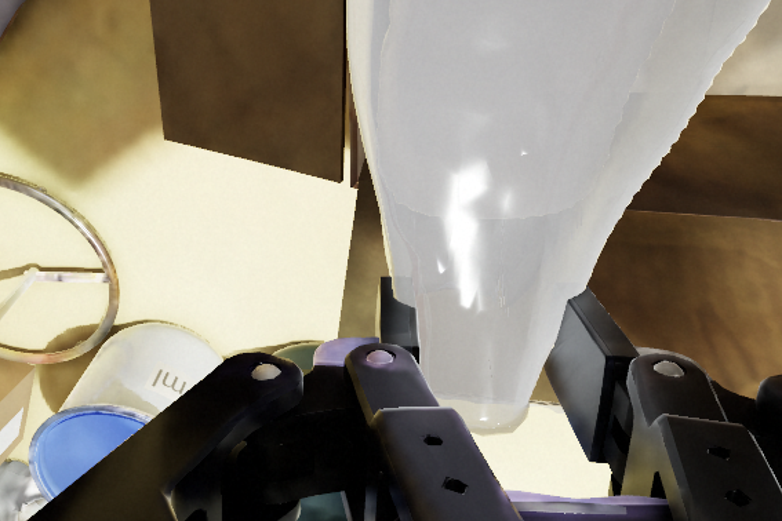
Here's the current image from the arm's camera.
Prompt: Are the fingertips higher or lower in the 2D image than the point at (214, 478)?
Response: higher

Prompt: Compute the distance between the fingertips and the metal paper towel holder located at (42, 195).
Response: 0.323 metres

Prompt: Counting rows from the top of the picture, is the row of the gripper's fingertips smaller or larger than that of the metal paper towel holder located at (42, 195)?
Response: larger

